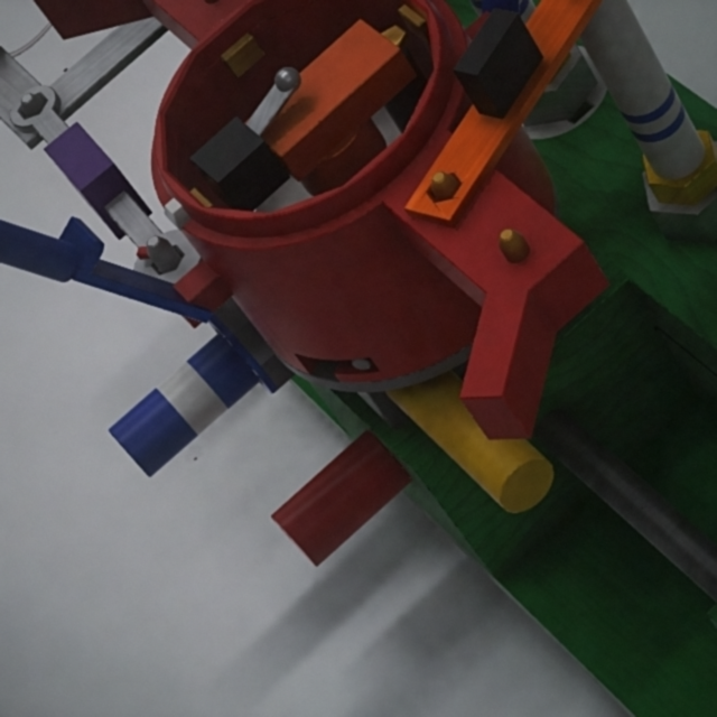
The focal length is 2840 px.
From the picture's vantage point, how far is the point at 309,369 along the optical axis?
2.217ft

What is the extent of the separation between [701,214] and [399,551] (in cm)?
13.5

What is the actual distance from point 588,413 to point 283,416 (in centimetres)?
12.0

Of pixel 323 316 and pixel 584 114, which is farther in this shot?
pixel 584 114

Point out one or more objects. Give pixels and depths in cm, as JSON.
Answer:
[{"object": "red cylinder", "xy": [337, 485], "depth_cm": 69.9}, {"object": "orange bar", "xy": [501, 100], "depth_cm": 61.4}, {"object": "blue cylinder", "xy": [178, 425], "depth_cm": 70.2}, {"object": "black block", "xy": [221, 164], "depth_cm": 64.2}]

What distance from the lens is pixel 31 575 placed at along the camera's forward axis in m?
0.804

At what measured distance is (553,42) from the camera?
0.623 m

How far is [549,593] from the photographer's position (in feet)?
2.335

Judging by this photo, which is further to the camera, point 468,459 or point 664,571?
point 664,571

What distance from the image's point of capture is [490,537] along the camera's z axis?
0.711 meters

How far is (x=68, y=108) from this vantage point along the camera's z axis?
0.741 metres

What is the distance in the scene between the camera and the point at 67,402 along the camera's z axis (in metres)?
0.838

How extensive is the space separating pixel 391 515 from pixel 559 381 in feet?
0.281

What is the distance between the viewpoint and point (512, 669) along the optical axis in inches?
28.21

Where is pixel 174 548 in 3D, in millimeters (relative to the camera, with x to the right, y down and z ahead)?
(-51, 53, 787)

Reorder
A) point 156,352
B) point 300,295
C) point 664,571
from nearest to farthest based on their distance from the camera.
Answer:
point 300,295
point 664,571
point 156,352

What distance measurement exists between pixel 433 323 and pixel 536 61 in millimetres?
69

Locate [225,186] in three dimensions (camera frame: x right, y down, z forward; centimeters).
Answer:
(-3.0, -3.9, 64.1)
